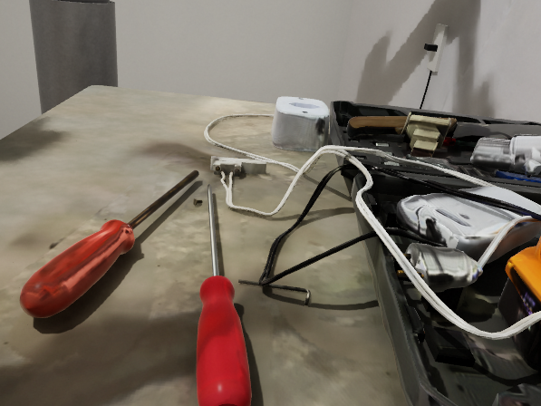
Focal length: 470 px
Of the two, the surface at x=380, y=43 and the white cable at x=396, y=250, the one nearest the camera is the white cable at x=396, y=250.
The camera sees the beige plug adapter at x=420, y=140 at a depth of 55 centimetres.
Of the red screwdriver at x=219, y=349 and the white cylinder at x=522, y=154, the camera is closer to the red screwdriver.
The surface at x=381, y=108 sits 64 centimetres from the camera.
